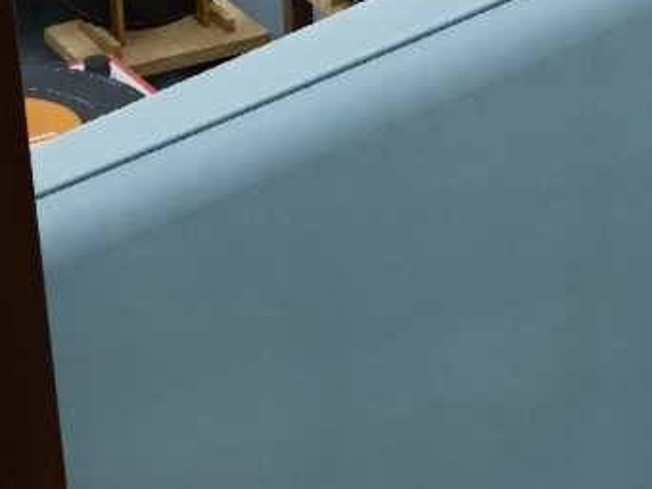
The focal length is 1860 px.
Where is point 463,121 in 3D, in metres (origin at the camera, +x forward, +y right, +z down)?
(0.789, 0.057, -0.051)

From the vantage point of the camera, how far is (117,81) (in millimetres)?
1035

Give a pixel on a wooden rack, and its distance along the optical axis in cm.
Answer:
(225, 23), 120.4 cm

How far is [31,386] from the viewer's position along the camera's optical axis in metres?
0.433

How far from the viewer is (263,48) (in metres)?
0.789

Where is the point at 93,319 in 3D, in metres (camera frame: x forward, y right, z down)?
(0.750, -0.094, 0.030)

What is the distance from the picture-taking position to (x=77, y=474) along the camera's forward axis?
784mm

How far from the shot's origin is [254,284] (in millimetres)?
779

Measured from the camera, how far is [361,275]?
31.62 inches

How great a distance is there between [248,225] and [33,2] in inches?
22.76

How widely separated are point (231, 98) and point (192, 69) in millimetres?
438

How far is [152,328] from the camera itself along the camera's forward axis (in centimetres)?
76.6

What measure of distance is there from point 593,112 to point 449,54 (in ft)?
0.259

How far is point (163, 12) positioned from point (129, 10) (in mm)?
25

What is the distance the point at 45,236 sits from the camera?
726 millimetres
